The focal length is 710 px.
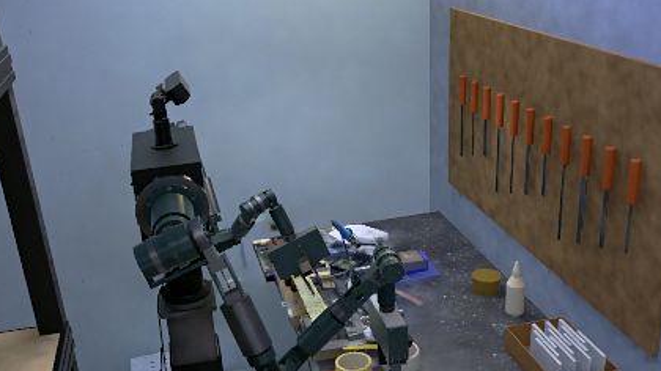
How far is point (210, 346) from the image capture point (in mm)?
1885

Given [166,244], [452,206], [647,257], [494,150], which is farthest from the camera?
[452,206]

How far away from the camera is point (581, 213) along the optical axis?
178.3 centimetres

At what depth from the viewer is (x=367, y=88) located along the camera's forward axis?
8.867ft

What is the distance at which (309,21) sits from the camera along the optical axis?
2563 millimetres

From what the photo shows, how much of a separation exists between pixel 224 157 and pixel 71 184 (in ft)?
1.864

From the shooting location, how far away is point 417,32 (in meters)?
2.675

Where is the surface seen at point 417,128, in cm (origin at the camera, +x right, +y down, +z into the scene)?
(33.8, -22.3, 280.8)

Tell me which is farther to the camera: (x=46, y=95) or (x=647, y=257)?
(x=46, y=95)

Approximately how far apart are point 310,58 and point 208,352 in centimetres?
119.2

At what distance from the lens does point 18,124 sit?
3.268 feet

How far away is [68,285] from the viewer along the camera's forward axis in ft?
8.801

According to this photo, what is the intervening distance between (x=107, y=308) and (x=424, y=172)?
1.372 m

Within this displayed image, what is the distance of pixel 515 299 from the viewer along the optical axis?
199.3 cm

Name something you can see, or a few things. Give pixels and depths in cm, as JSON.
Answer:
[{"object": "glue bottle", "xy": [518, 283], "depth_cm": 198.0}]

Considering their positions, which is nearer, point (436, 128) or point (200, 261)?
point (200, 261)

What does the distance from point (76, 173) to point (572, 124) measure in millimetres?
1697

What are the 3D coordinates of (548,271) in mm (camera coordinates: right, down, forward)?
(612, 242, 2044)
